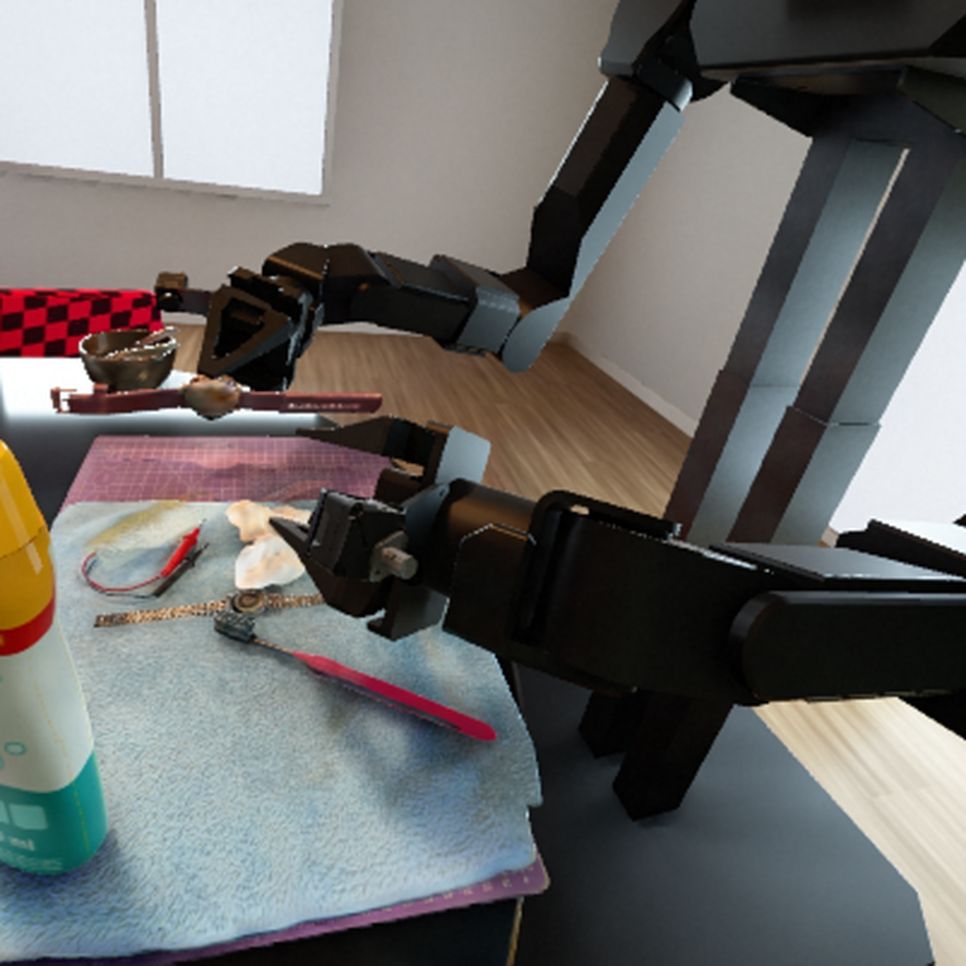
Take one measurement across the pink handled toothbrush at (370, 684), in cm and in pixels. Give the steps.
Actual size ≈ 18.9 cm
Opposite edges: (214, 618), (494, 738)
Size in pixels = sqrt((494 - 214)^2 + (738 - 618)^2) = 305 px
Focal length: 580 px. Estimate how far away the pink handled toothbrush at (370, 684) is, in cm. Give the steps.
Depth = focal length * actual size / size in pixels = 580 * 18.9 / 305 = 35.9 cm
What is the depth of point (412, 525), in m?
0.24
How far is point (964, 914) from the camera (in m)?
1.00
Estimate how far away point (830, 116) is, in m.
0.55
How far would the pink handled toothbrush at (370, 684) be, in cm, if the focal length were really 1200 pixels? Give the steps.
Depth = focal length * actual size / size in pixels = 1200 * 18.9 / 305 = 74.4 cm
